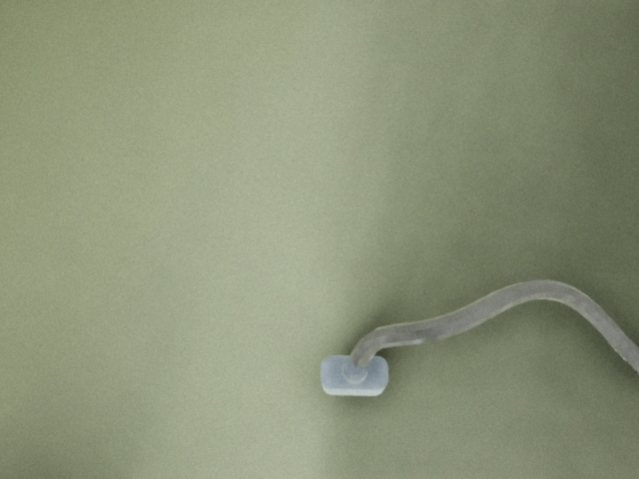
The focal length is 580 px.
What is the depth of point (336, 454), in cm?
14.5
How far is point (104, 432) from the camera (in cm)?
15.0
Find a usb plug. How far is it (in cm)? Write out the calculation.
Position in the image: (339, 374)
Endpoints: (320, 374), (388, 376)
Span in the image = √((388 − 320)² + (376 − 374)²) = 68 px
Actual span ≈ 1.4 cm
Depth = focal length × actual span / span in the image = 580 × 1.4 / 68 = 11.9 cm
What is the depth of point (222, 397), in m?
0.151
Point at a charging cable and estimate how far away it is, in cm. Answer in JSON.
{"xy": [393, 335], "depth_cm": 10.9}
